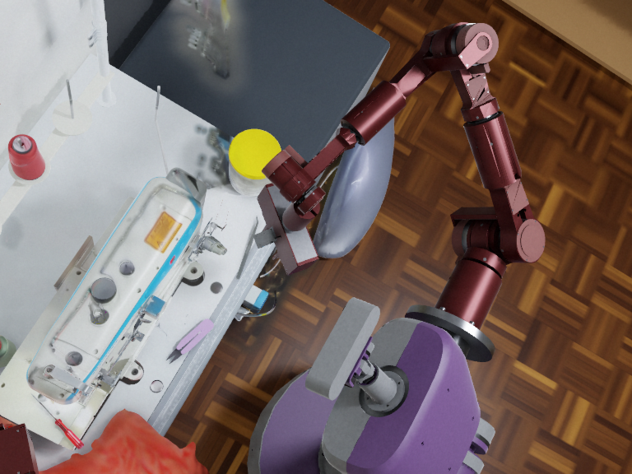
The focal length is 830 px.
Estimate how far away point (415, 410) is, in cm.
133.0
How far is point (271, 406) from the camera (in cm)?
222.7
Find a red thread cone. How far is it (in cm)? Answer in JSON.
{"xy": [24, 157], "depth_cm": 144.5}
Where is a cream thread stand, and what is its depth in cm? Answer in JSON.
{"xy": [63, 115], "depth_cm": 160.2}
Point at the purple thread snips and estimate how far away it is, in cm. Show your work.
Position in the image: (206, 328)
Endpoints: (173, 356), (211, 321)
Span in the image = √((211 - 173)² + (356 - 321)²) = 52 px
True span ≈ 10.2 cm
Depth = focal length · true span / span in the image = 830 · 10.2 / 52 = 162.8 cm
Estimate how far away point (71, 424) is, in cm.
151.3
